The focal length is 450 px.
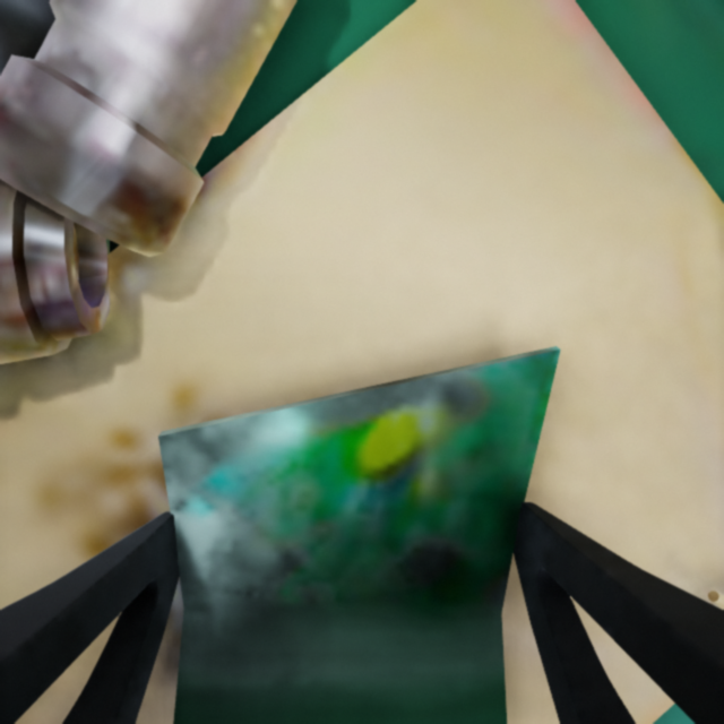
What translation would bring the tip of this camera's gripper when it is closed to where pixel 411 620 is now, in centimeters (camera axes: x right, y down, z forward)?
(1.5, 2.4, 0.2)

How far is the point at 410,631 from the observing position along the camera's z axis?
0.365ft

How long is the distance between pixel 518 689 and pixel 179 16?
0.547 ft

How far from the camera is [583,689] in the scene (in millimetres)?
84

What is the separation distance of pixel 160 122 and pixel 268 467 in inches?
2.84

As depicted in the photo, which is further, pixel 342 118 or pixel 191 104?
pixel 342 118

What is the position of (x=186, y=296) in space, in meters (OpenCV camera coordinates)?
(-0.042, -0.016, 0.110)

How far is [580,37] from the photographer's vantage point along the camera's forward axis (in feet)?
0.36

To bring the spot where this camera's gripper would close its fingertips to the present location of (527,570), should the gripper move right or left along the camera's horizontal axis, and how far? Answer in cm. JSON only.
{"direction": "right", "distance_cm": 4.0}

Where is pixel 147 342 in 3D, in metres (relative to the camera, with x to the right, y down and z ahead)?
(-0.052, -0.005, 0.110)

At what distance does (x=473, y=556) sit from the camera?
11.1cm

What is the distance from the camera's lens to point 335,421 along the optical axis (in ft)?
0.32

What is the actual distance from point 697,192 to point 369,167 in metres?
0.08

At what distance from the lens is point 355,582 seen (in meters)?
0.11

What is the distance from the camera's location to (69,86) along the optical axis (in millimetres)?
77

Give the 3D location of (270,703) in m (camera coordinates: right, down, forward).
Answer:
(-0.021, 0.077, 0.103)

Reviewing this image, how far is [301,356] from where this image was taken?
111 millimetres

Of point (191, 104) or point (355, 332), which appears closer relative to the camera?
point (191, 104)

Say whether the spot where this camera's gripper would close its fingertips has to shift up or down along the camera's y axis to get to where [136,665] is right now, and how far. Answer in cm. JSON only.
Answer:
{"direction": "down", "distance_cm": 1.9}

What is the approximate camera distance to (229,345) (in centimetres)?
11.1

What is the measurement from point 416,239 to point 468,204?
1.5 cm

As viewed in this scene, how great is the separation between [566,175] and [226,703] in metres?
0.15

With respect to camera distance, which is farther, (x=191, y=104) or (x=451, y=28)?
(x=451, y=28)

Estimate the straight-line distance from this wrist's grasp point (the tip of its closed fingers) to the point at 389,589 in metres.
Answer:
0.02

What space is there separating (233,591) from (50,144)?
101 millimetres
